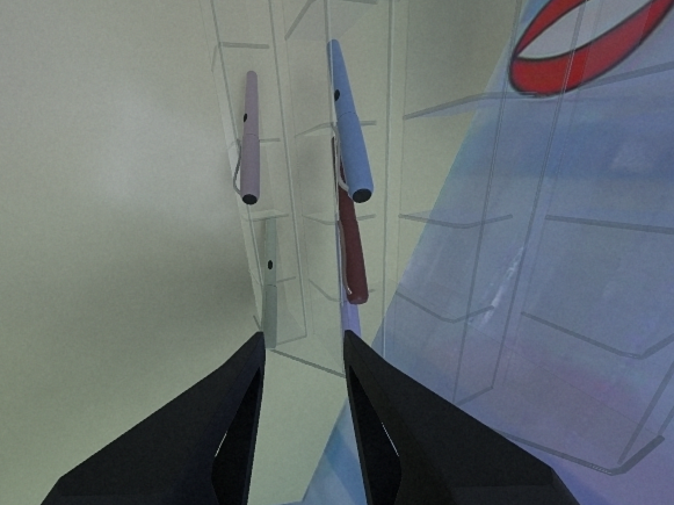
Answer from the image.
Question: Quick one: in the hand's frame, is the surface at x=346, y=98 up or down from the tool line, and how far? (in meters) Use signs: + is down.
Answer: -0.102

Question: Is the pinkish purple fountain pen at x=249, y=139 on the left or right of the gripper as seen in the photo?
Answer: left

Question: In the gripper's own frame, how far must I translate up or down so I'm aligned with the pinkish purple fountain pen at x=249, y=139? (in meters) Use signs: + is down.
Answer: -0.080

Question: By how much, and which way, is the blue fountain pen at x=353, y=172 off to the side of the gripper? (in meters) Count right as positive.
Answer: 0.025

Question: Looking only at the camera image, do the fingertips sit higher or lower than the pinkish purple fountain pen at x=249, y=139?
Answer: lower

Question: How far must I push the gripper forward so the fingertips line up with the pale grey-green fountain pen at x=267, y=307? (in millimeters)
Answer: 99

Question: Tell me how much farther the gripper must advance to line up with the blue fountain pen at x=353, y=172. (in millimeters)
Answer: 49

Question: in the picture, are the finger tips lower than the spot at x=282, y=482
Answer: no

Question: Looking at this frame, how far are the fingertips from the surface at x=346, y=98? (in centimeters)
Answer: 14.2

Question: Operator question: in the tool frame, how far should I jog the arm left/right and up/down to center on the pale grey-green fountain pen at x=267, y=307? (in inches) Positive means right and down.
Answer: (-1.2, 1.9)

